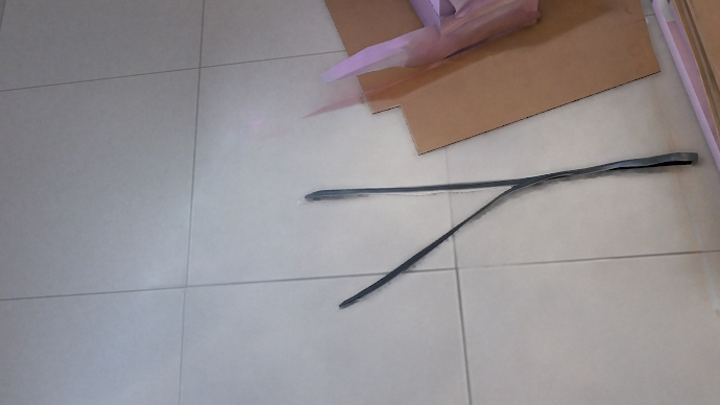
In this image, the depth of the dark grey strap seen at (366, 291) is roughly four feet.
The scene depth at the spot at pixel (142, 99) is four feet.
When the spot at pixel (153, 288) and the spot at pixel (268, 36) are compared by camera distance, the farther is the spot at pixel (268, 36).
